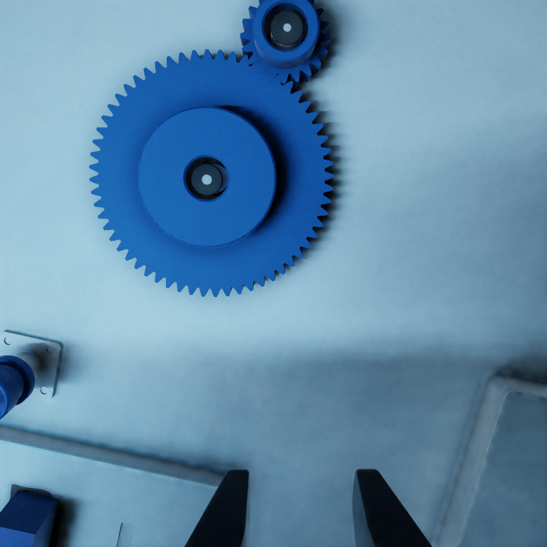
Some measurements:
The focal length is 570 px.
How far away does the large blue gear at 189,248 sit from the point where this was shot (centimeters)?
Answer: 15cm
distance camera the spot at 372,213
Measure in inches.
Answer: 6in
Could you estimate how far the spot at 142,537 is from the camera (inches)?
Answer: 7in
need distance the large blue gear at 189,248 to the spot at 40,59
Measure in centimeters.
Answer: 6cm
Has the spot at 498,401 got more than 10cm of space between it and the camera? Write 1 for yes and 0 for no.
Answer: 1
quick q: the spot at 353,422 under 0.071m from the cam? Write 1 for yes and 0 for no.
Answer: 0
